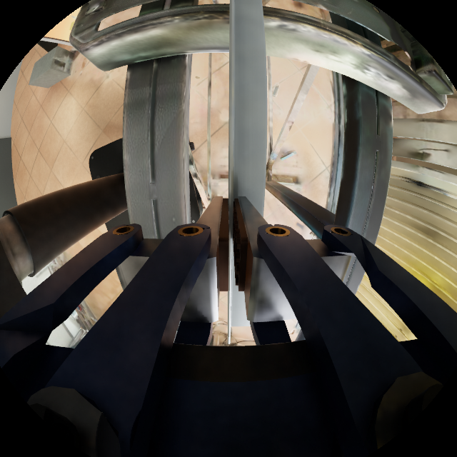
- gripper tip distance to the grey steel rail near x=372, y=141: 0.194 metres.
